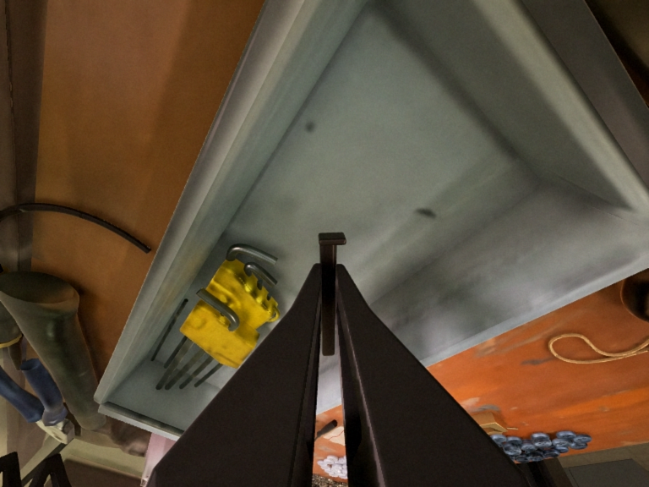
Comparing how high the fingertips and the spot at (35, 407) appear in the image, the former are higher.
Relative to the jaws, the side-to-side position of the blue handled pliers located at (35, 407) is 31.8 cm left.
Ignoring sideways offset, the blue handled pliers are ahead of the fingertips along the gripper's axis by 1.3 cm.
